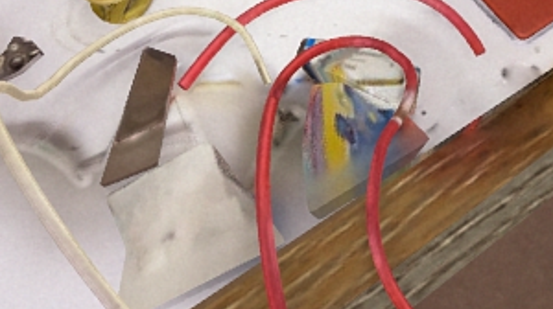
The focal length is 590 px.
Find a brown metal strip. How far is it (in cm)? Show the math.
Position in the image: (155, 67)
Opposite edges: (127, 178), (167, 53)
Size in the image = sqrt((167 - 127)^2 + (178 - 53)^2) = 131 px
True size ≈ 6.1 cm
Depth = focal length * true size / size in the image = 590 * 6.1 / 131 = 27.5 cm
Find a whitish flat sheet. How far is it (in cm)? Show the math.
Position in the image: (194, 240)
Opposite edges: (125, 252), (246, 190)
Size in the image = sqrt((246 - 125)^2 + (252 - 190)^2) = 136 px
True size ≈ 5.5 cm
Depth = focal length * true size / size in the image = 590 * 5.5 / 136 = 23.9 cm
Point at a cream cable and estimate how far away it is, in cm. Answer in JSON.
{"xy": [65, 247], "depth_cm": 13.9}
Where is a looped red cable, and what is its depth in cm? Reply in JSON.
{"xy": [399, 300], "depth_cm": 21.0}
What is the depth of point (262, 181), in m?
0.196
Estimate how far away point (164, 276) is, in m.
0.235
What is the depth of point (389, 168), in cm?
24.4
